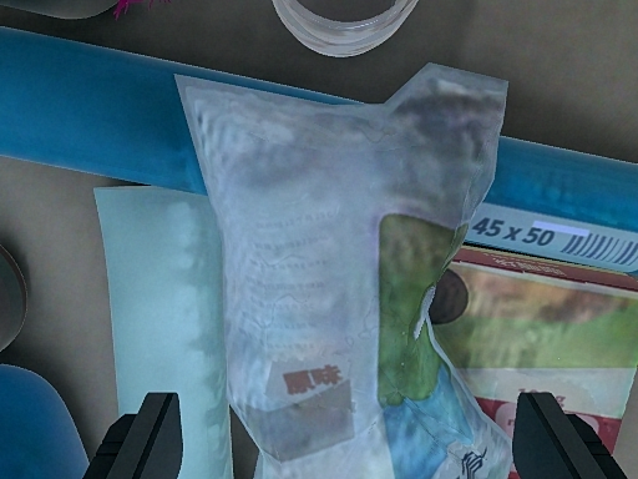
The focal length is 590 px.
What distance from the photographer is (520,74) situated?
24.3 cm

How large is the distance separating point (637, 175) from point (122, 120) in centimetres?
18.5

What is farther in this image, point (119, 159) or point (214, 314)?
point (214, 314)

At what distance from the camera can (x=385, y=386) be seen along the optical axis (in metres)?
0.195

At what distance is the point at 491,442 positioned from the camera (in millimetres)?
223

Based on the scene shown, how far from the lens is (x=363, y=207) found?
0.192 meters

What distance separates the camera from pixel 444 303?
23.5cm

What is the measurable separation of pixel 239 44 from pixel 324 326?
0.121 metres

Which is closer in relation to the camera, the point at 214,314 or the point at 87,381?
the point at 214,314

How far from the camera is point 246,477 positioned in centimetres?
28.9

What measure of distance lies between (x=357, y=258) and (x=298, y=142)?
42 mm

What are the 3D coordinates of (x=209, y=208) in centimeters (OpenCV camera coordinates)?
(-4.2, -1.2, 22.7)

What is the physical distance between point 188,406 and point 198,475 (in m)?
0.031

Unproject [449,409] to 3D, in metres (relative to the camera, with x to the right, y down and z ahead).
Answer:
(0.045, 0.059, 0.204)

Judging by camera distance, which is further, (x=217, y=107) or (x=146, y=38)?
(x=146, y=38)

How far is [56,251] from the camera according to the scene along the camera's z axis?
0.260m

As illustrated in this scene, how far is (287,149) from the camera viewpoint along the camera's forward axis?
192 mm
